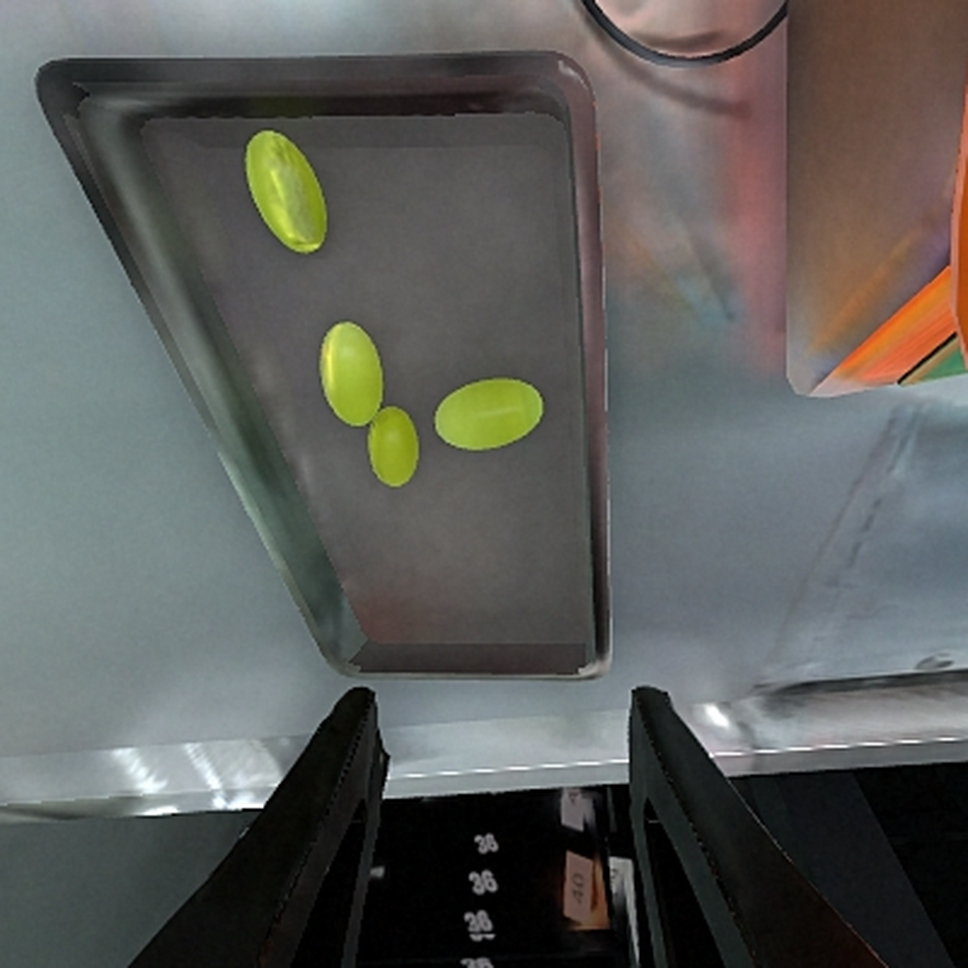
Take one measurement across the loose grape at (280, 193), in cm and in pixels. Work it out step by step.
Real size ≈ 1.7 cm
Endpoints: (256, 206), (317, 176)
Size in the image = √((317 - 256)² + (206 - 176)²) = 68 px
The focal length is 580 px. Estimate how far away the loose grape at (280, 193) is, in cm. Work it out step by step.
Distance = focal length · real size / size in the image = 580 · 1.7 / 68 = 14.5 cm
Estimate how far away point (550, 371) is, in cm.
17.8
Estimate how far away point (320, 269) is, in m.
0.164
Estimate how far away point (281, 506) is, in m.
0.182
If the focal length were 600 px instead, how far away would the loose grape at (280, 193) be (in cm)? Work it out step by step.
Distance = focal length · real size / size in the image = 600 · 1.7 / 68 = 15.0 cm
